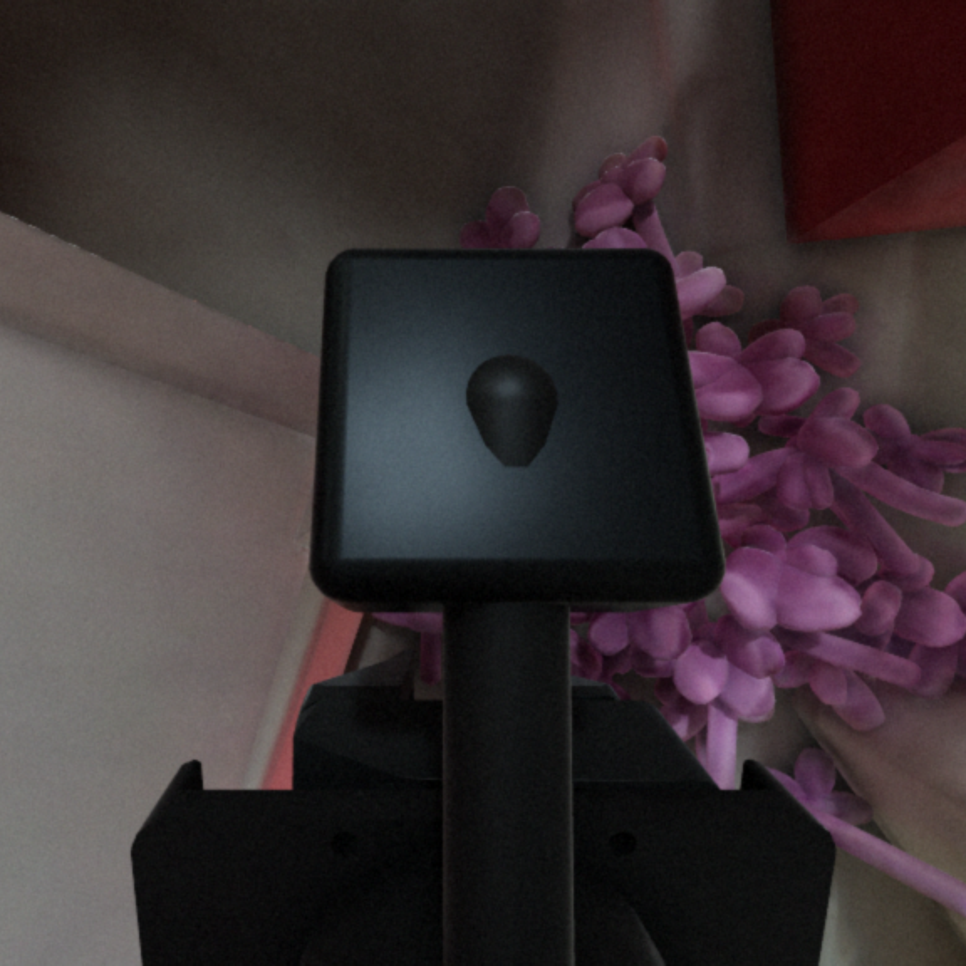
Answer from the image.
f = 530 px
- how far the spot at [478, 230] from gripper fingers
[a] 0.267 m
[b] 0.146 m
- [b] 0.146 m
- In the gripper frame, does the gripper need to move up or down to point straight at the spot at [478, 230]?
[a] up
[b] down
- [a] up
